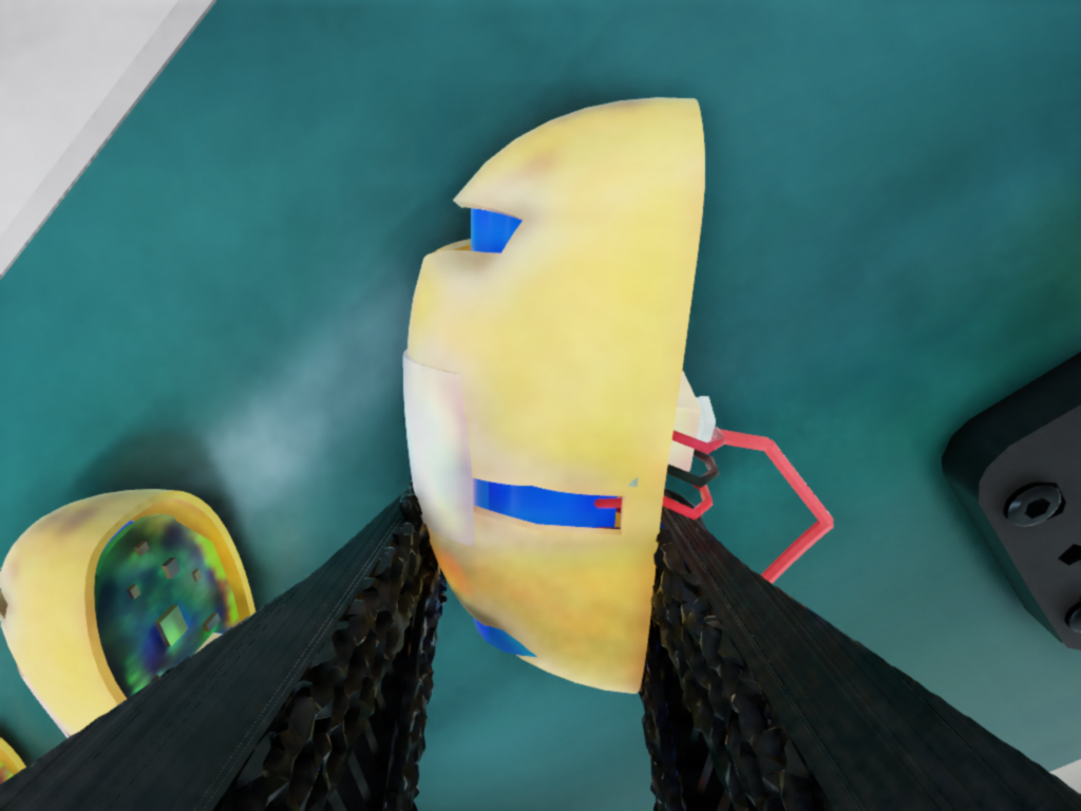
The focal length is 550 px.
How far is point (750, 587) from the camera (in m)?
0.060
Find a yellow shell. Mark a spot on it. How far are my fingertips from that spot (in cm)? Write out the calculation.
Where the fingertips would meet: at (533, 501), depth ~ 10.2 cm
Yellow shell: at (507, 436), depth ~ 7.0 cm
Ahead = object depth - fingertip depth = 7.0 - 10.2 = -3.2 cm
Right of the fingertips ~ -0.3 cm
Down from the fingertips ~ -1.4 cm
Straight-line distance = sqrt(ahead**2 + right**2 + down**2) = sqrt((-3.2)**2 + (-0.3)**2 + (-1.4)**2) = 3.5 cm
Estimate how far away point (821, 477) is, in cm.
11.2
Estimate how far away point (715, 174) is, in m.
0.085
